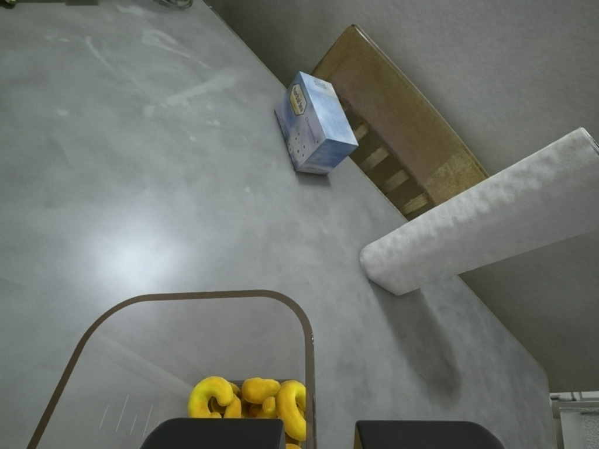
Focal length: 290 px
As for the white paper towel roll at (553, 205) and the light blue tea box at (310, 144), the farther away is the light blue tea box.
The distance between the lens and point (3, 367) is 20 centimetres.
In this image, the depth of the chair at (412, 115) is roughly 54 centimetres.
From the lens, the puff at (202, 401) is about 20 centimetres away.
Between point (392, 123) and point (285, 156), the one that comes first in depth is point (285, 156).
Of point (128, 262) and point (300, 228), the one nearer the lens is point (128, 262).
In the real scene, the puff at (202, 401) and the white paper towel roll at (553, 205) are separated by 34 centimetres, point to point.
